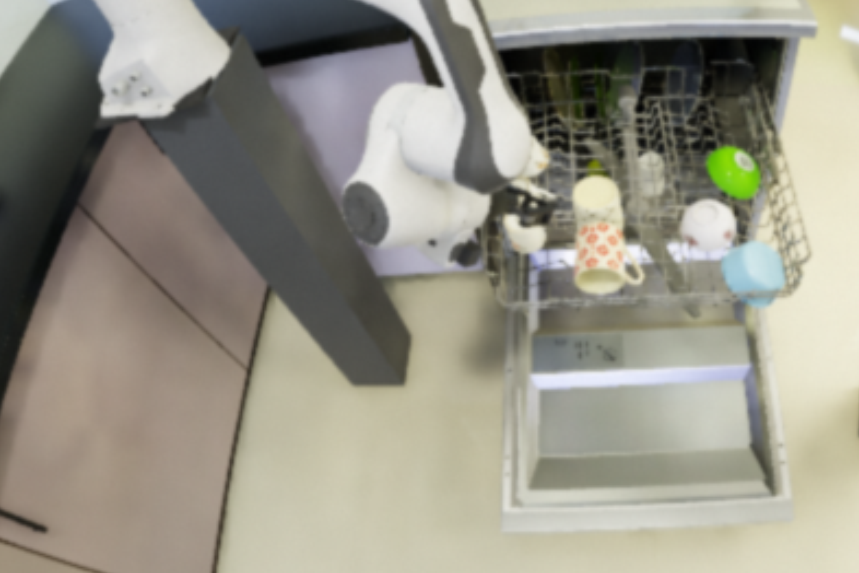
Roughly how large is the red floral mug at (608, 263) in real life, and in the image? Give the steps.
Physical size ~ 11.6 cm
Opposite edges: (608, 223), (608, 293)
Apparent size = 293 - 223 = 70 px
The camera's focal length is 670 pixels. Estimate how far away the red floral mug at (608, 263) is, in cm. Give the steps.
Depth = focal length * physical size / apparent size = 670 * 11.6 / 70 = 111.0 cm
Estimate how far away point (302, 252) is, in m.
1.139
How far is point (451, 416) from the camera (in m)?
1.604
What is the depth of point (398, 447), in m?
1.588
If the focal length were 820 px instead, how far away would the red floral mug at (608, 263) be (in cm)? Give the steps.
Depth = focal length * physical size / apparent size = 820 * 11.6 / 70 = 135.9 cm
